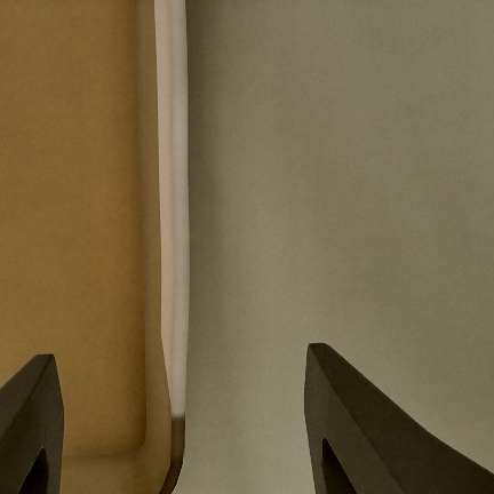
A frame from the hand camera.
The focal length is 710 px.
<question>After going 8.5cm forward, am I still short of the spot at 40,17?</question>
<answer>No</answer>
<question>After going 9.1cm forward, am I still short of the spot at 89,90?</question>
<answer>No</answer>
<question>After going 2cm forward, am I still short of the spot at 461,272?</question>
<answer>Yes</answer>
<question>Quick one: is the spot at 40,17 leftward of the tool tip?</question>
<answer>Yes</answer>
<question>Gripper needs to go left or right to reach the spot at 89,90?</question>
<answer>The answer is left.</answer>
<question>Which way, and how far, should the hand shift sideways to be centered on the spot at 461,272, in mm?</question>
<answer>Looks like 64mm right.</answer>
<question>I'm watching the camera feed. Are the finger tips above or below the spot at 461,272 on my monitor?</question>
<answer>The finger tips appear below the spot at 461,272 in the frame.</answer>
